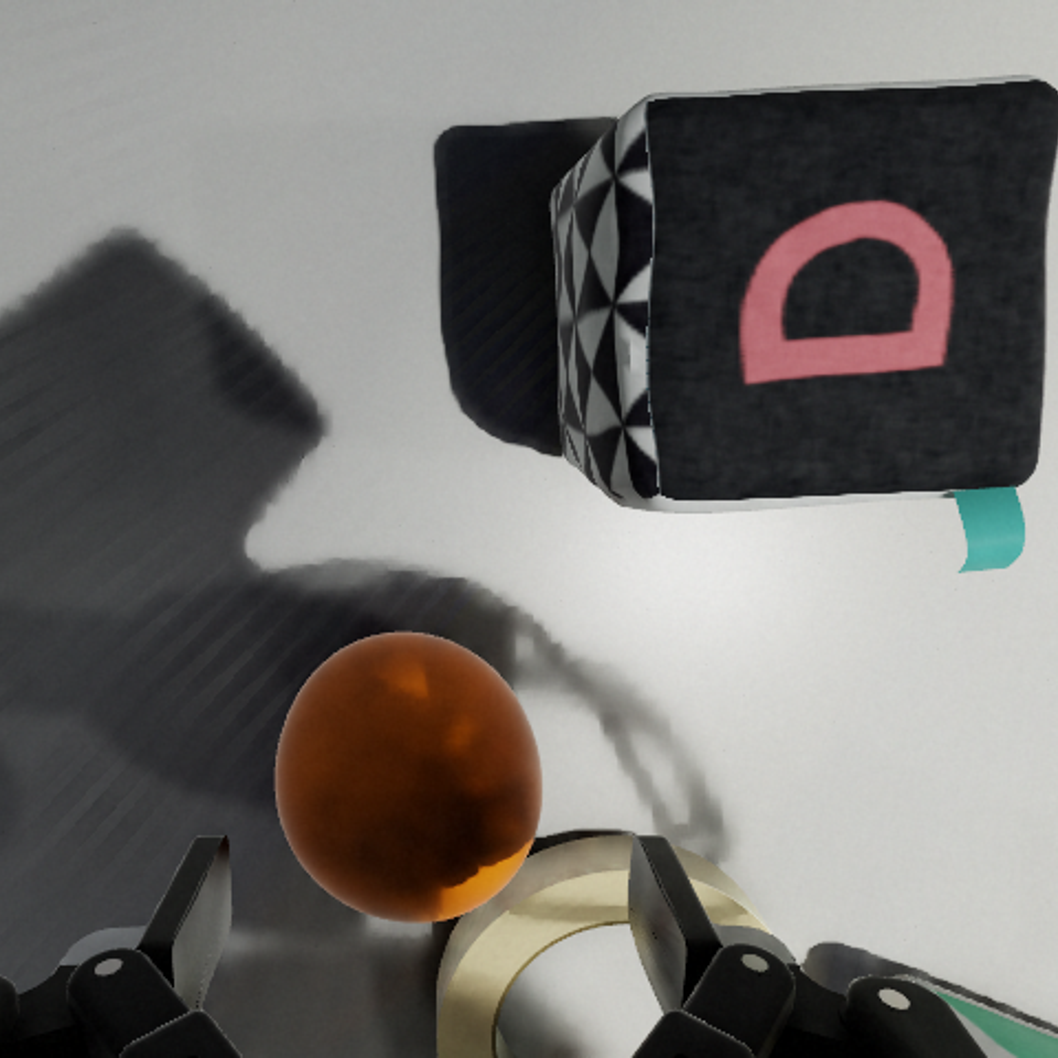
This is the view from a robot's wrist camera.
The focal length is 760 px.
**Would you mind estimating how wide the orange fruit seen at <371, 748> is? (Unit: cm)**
6 cm

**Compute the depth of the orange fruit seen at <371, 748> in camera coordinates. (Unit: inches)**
7 in

